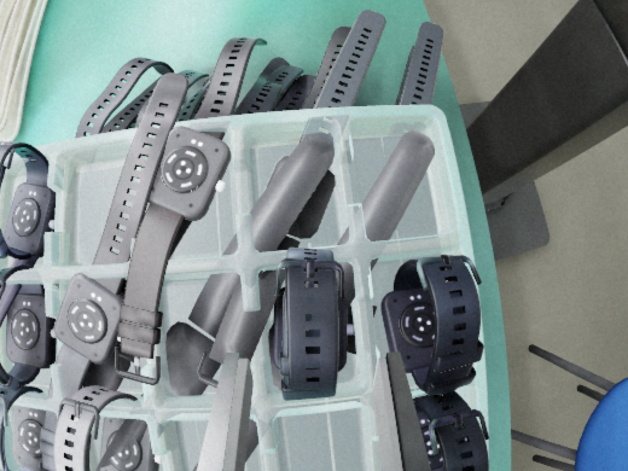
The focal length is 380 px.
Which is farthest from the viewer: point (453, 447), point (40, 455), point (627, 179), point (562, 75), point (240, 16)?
point (627, 179)

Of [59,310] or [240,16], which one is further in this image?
[240,16]

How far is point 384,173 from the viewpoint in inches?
7.73

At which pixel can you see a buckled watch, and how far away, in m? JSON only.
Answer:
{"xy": [319, 326], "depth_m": 0.143}

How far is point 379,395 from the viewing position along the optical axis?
0.10m

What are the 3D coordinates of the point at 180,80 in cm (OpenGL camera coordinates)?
(-7.5, 8.6, -19.2)

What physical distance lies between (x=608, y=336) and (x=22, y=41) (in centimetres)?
159.9

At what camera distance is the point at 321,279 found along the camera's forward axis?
150 mm

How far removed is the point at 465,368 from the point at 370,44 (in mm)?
195

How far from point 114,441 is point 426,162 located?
233 mm

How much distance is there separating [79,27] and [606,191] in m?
1.53

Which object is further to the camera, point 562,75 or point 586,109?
point 562,75

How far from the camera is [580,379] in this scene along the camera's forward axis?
0.98 meters

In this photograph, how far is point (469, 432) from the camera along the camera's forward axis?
0.14 m

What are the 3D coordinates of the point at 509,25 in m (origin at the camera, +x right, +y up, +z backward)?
(0.762, 0.803, -1.189)

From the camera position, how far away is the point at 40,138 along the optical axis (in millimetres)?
288

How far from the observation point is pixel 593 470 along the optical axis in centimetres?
54.5

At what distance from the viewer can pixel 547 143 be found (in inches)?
21.29
